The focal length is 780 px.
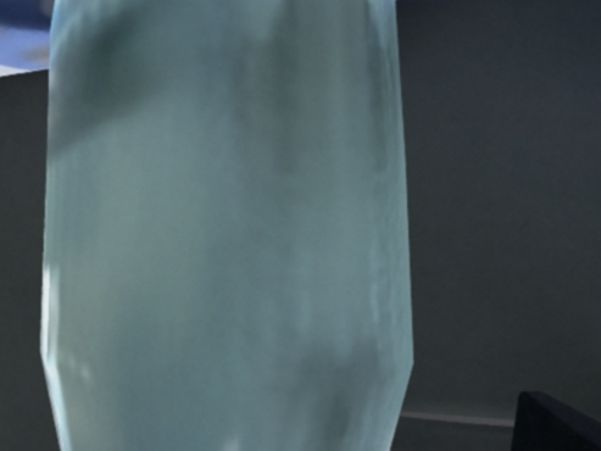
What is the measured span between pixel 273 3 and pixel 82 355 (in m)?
0.058

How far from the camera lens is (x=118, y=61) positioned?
0.111 meters

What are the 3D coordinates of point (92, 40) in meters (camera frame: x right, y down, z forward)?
(-0.032, -0.028, 0.116)

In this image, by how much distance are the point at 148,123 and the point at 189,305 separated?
0.026 m

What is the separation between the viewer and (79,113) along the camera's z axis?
0.390 feet

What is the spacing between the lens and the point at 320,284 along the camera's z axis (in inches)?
3.96

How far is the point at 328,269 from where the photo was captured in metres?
0.101

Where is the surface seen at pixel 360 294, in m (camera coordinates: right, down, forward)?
(0.008, 0.009, 0.103)

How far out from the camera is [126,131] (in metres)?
0.109

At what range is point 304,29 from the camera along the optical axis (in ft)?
0.333

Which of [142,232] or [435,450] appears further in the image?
[435,450]

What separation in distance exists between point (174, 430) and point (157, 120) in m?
0.042

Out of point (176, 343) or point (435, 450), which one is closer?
point (176, 343)

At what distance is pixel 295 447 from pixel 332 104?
0.045 metres

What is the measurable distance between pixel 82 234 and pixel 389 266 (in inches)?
1.81

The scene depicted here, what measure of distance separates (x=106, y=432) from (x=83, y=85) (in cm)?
5.2

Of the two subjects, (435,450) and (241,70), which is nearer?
(241,70)

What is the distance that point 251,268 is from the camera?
100 millimetres

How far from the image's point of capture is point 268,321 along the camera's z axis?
0.099 metres

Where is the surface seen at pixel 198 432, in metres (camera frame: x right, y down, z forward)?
(-0.013, 0.027, 0.103)

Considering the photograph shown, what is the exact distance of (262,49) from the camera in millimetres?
101
